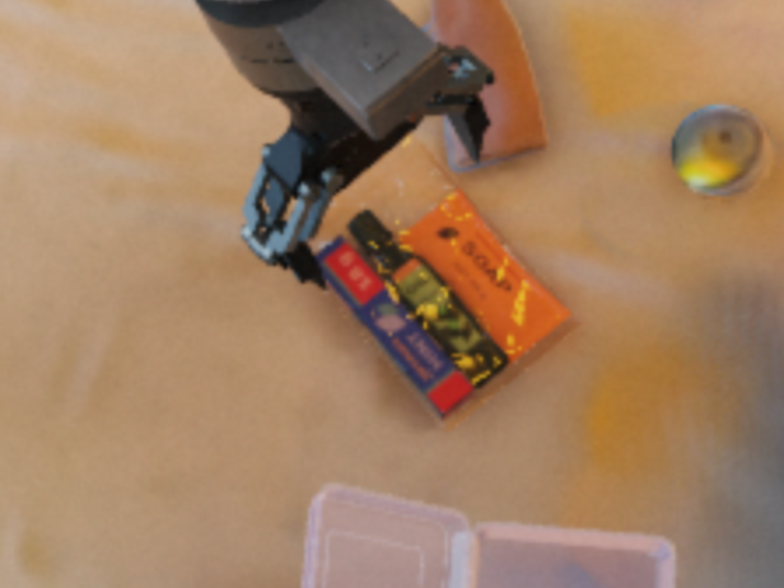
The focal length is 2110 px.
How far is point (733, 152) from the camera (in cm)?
117.4
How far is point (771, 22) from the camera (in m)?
1.212
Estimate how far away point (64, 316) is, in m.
1.224
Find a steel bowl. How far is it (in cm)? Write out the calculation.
Position in the image: (740, 148)
Endpoints: (672, 152), (777, 152)
Span in pixels = 777 − 672 = 105 px
Actual span ≈ 5.7 cm
Distance from the camera = focal length × actual span / span in pixels = 2110 × 5.7 / 105 = 114.5 cm
